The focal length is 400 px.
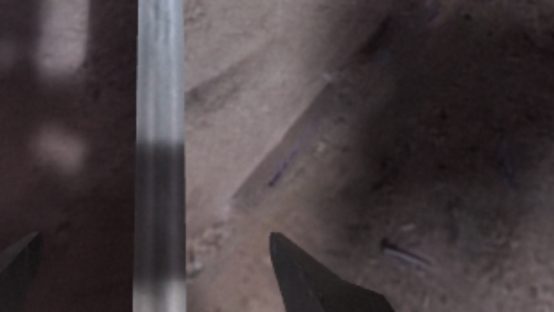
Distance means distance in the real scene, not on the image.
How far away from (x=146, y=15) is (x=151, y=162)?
5.1 cm

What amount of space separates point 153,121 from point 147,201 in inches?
1.00

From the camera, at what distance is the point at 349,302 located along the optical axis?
0.265 ft

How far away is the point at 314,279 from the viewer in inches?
3.43

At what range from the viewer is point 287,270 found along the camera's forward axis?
0.099 metres

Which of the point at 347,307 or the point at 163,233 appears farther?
the point at 163,233

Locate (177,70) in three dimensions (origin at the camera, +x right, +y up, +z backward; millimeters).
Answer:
(-33, 28, -130)

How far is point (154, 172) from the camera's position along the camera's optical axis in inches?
4.94

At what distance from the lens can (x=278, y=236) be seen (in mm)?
109

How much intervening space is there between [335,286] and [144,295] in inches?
2.51

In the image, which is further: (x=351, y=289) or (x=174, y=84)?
(x=174, y=84)

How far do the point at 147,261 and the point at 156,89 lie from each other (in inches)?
2.12

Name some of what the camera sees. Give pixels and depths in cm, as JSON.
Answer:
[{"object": "long narrow bar", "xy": [161, 142], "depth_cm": 12.7}]

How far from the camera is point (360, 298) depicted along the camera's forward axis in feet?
0.269

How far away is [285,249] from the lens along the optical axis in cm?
10.1

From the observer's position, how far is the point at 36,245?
9.5cm

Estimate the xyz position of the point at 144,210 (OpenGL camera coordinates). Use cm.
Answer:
(-4.1, -1.7, -12.4)
